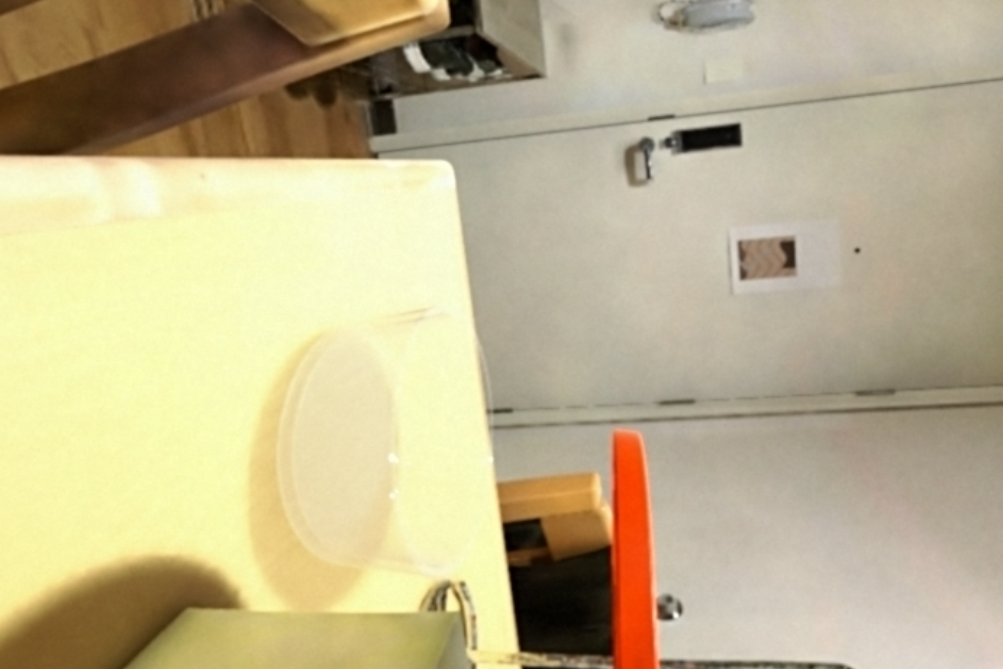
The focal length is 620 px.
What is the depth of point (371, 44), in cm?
33.2
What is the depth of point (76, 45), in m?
1.050
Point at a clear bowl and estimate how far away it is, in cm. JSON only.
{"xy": [354, 428], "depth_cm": 29.4}
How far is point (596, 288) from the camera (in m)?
2.033
